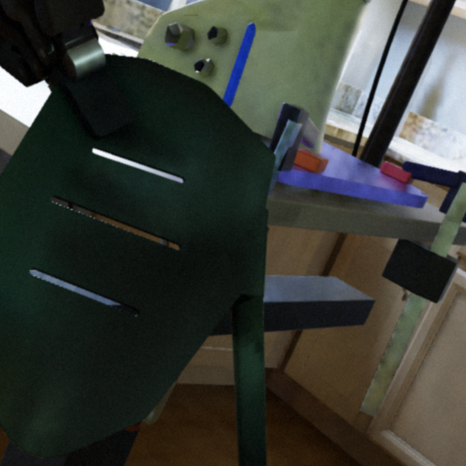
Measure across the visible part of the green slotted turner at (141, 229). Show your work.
Physical size: about 18.0 cm
Edges: (83, 447), (184, 74)
Apparent size = sqrt((184 - 83)^2 + (447 - 74)^2) = 386 px
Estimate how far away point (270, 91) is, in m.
0.815
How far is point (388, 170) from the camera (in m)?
0.946
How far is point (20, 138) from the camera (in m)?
0.578
